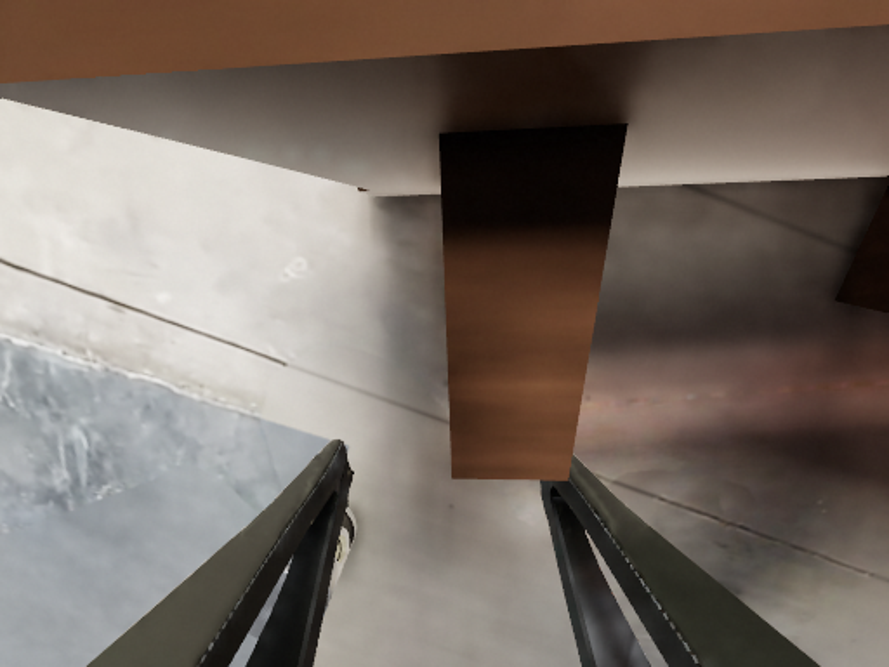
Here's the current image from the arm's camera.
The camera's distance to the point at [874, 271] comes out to 15.3 cm.
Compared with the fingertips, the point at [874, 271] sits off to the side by 22.3 cm right.
